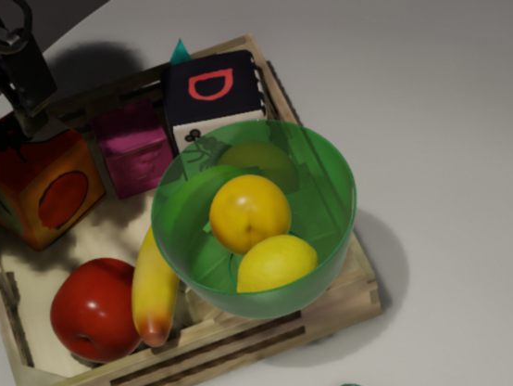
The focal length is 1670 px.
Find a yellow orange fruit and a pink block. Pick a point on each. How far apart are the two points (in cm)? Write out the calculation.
Yellow orange fruit: pixel (233, 215), depth ≈ 124.2 cm
Pink block: pixel (138, 153), depth ≈ 139.4 cm
Difference in the image plane ≈ 10.3 cm
Depth difference = 139.4 - 124.2 = 15.2 cm
Total distance = √(difference in the image plane² + depth difference²) = √(10.3² + 15.2²) = 18.4 cm
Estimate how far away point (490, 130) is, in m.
1.42
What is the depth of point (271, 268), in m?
1.22
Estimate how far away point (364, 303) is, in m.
1.29
